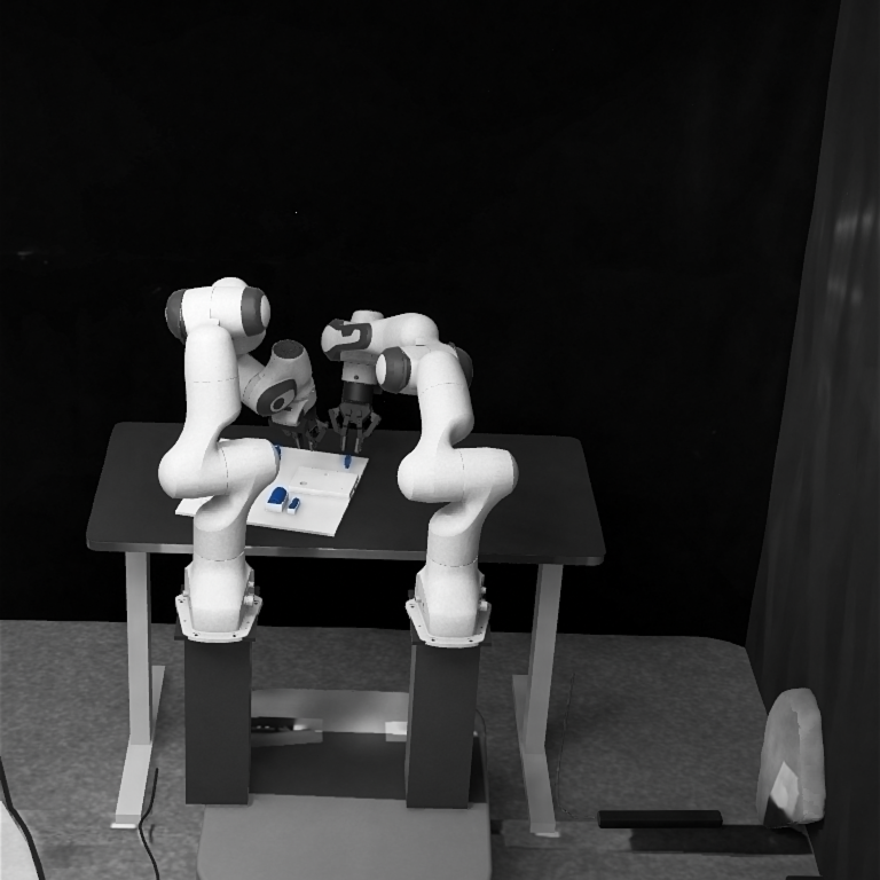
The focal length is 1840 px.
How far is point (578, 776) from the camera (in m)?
4.823
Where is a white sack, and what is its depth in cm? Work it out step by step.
Location: (794, 765)
Endpoints: (785, 691), (792, 826)
Apparent span = √((792 − 785)² + (826 − 691)²) = 135 px
Real span ≈ 33.5 cm
Depth = focal length × real span / apparent span = 1840 × 33.5 / 135 = 456.6 cm
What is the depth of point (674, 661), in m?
5.320
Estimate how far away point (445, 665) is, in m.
4.017
